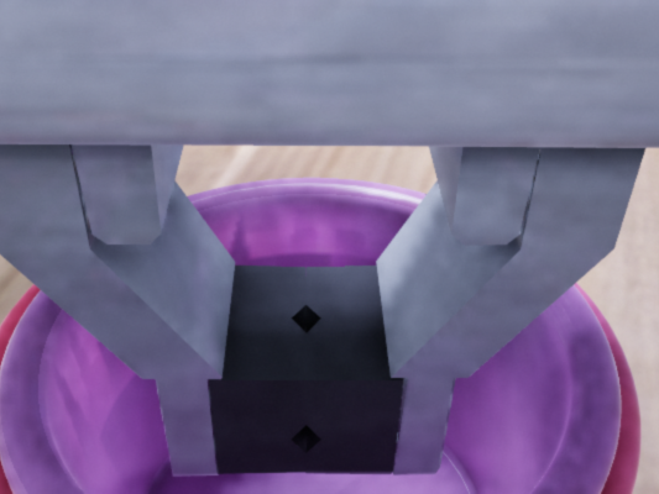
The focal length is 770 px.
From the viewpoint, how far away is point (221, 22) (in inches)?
1.68

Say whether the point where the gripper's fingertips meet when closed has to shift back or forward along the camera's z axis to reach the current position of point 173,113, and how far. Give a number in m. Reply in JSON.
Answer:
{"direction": "back", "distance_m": 0.042}

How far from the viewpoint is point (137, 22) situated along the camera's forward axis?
0.04 meters

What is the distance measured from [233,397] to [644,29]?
0.162ft

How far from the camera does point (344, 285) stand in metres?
0.09

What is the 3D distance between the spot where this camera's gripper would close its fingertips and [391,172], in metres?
0.12

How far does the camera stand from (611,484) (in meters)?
0.07

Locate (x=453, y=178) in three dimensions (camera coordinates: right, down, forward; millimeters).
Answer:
(10, -5, 61)

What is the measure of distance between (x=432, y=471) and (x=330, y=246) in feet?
0.12

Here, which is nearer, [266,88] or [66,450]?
[266,88]

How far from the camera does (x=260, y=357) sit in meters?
0.08

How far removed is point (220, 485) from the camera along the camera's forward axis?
4.15 inches

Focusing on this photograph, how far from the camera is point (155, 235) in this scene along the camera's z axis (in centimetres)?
6.1

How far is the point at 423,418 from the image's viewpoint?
77 mm

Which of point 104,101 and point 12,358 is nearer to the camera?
point 104,101

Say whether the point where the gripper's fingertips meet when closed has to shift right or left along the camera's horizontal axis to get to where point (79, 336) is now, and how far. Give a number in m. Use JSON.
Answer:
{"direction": "left", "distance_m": 0.024}

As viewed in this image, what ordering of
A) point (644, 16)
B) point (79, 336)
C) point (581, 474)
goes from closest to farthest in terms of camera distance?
1. point (644, 16)
2. point (581, 474)
3. point (79, 336)

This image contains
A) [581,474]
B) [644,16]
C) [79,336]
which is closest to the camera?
[644,16]

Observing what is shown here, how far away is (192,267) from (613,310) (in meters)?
0.11

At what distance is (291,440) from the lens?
0.260ft

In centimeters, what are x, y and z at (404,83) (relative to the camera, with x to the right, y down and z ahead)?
(0.4, -1.0, 4.6)

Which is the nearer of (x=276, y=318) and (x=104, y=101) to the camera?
(x=104, y=101)

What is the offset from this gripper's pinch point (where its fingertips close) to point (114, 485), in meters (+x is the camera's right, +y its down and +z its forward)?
(-0.022, -0.009, 0.004)

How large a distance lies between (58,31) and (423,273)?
44mm

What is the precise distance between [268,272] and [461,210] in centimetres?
3.2

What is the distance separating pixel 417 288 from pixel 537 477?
24 mm

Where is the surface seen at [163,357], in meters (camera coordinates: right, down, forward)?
(-0.015, 0.010, 0.071)
